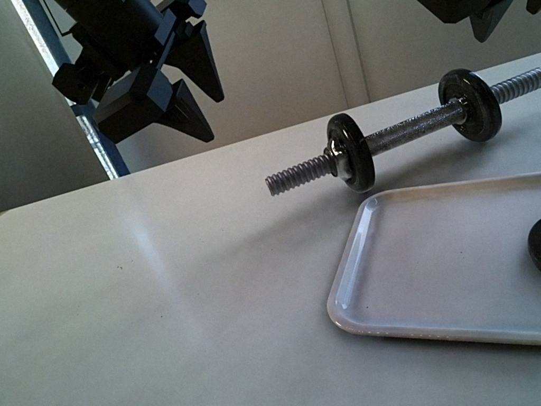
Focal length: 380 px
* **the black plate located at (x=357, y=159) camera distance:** 40 centimetres
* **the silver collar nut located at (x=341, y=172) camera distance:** 43 centimetres
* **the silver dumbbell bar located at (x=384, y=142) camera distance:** 43 centimetres
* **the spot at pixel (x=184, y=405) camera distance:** 26 centimetres
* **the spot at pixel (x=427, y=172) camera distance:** 44 centimetres
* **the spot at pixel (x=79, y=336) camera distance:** 38 centimetres
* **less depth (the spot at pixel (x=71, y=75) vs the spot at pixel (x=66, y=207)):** The spot at pixel (x=71, y=75)
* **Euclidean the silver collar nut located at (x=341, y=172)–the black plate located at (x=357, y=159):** 3 centimetres
